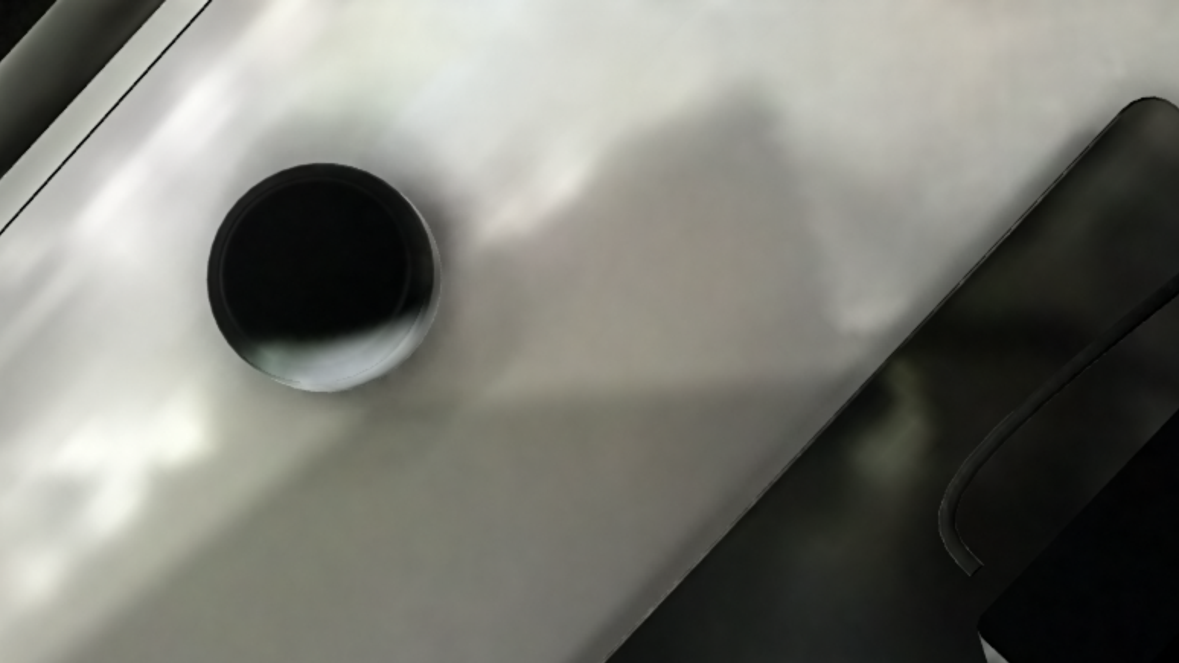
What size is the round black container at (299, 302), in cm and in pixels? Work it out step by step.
Real span ≈ 6.5 cm
Edges: (241, 196), (404, 360)
Span in the image = √((404 − 241)² + (360 − 196)²) = 231 px
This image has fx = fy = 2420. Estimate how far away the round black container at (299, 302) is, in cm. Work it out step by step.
Depth = focal length × real span ÷ span in the image = 2420 × 6.5 ÷ 231 = 68.1 cm
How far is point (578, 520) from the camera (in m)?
0.685
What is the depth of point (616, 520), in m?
0.683
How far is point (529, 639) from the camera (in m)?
0.685
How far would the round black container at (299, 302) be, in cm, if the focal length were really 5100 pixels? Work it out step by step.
Depth = focal length × real span ÷ span in the image = 5100 × 6.5 ÷ 231 = 143.5 cm
